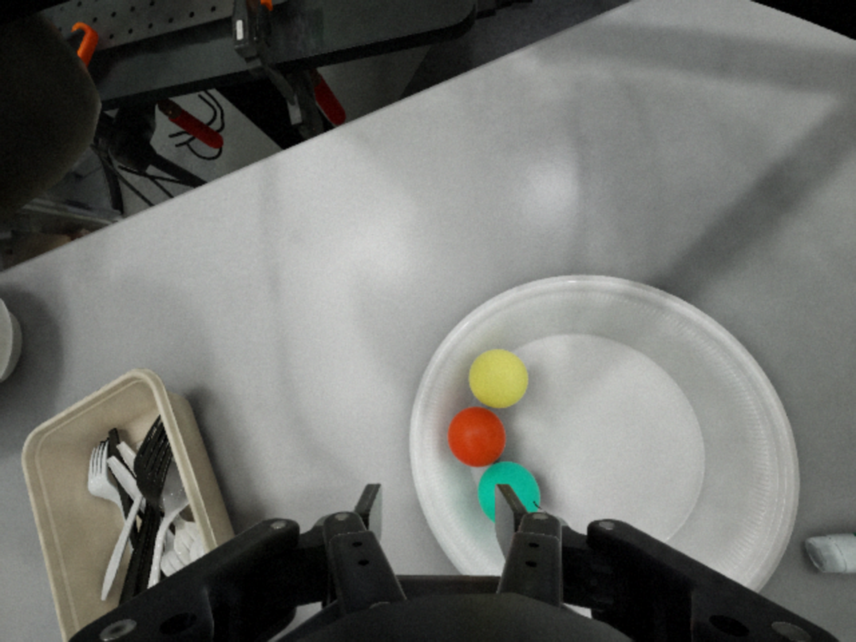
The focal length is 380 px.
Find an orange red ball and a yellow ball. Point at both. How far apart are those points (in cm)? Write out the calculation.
Orange red ball: at (474, 438), depth ≈ 24.2 cm
Yellow ball: at (490, 379), depth ≈ 24.3 cm
Offset across the image ≈ 3.8 cm
Depth offset = 24.3 - 24.2 = 0.1 cm
Total distance = √(offset across the image² + depth offset²) = √(3.8² + 0.1²) = 3.8 cm
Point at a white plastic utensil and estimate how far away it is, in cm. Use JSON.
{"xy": [117, 557], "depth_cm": 31.1}
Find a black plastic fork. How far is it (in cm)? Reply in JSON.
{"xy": [150, 464], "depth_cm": 30.5}
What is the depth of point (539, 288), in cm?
25.7
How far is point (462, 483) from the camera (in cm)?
27.2
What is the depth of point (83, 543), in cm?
31.7
